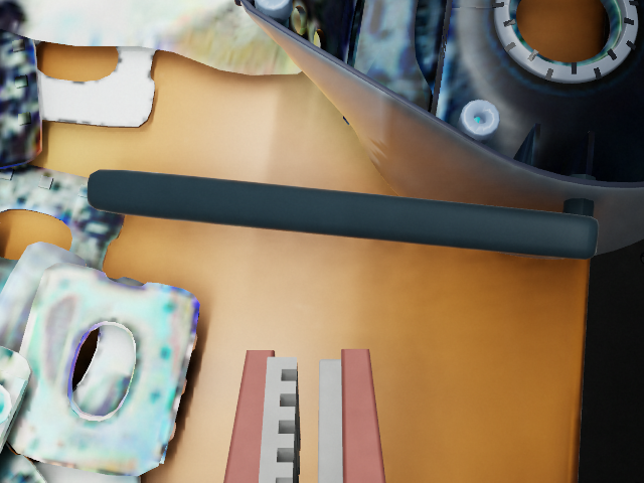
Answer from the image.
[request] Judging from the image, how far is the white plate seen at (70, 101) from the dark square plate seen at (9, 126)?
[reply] Roughly 0.7 inches.
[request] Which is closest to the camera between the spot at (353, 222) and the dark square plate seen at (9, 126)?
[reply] Closer: the spot at (353, 222)
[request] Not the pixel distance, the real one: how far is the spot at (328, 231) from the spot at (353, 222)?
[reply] About 0.3 inches.
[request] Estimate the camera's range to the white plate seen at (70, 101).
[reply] Depth: 9.5 inches.
